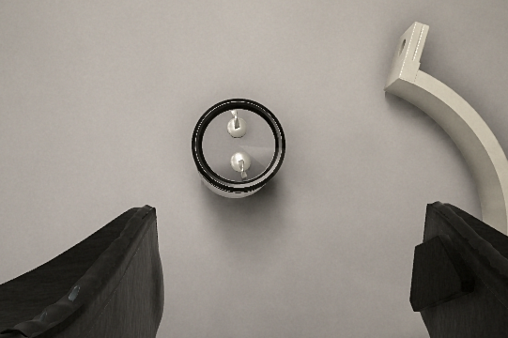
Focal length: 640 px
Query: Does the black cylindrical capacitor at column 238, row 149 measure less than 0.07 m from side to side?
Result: Yes
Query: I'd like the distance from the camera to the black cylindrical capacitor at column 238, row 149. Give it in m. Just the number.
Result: 0.189
